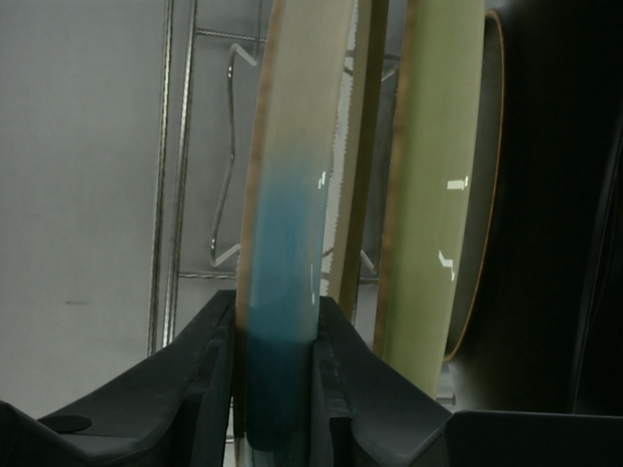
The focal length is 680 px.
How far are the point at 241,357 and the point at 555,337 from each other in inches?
3.28

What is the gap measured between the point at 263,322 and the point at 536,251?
87mm

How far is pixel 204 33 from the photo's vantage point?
0.297m

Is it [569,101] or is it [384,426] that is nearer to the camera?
[384,426]

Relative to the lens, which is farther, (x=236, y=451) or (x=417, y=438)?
(x=236, y=451)

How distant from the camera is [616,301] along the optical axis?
0.653ft

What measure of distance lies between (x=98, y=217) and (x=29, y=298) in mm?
50

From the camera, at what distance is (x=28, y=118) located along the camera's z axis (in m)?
0.310

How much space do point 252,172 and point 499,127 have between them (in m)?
0.112

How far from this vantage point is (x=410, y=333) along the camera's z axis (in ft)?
0.483

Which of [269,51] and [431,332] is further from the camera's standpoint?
[431,332]

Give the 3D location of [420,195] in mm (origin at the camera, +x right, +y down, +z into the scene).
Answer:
(23, -8, 141)

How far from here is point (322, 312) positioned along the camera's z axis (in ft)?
0.431

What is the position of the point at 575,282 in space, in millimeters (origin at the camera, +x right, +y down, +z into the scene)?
(62, 12, 160)

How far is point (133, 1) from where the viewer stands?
1.031 feet

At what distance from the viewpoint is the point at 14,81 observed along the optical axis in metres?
0.306

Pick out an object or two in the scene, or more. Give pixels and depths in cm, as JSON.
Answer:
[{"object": "beige green plate", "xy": [426, 132], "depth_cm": 14.0}, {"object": "wire dish rack", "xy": [185, 99], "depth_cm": 27.2}]

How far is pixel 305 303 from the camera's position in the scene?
11.2 cm
